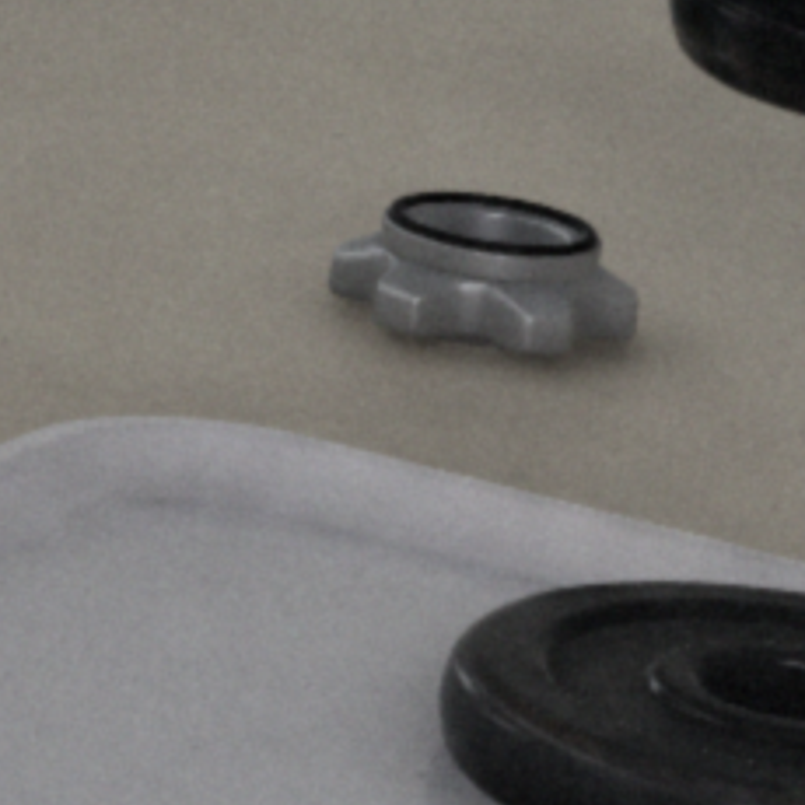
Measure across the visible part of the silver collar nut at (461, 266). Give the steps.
Actual size ~ 5.2 cm
Opposite edges: (340, 246), (636, 295)
Size in the image = sqrt((636 - 340)**2 + (295 - 246)**2) = 300 px
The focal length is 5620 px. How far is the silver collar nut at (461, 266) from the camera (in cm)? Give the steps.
Distance from the camera = focal length * actual size / size in the image = 5620 * 5.2 / 300 = 97.4 cm
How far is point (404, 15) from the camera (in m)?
1.21
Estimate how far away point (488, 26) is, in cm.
121.0
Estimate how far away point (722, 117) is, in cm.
116.0
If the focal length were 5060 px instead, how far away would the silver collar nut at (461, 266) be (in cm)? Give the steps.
Distance from the camera = focal length * actual size / size in the image = 5060 * 5.2 / 300 = 87.7 cm
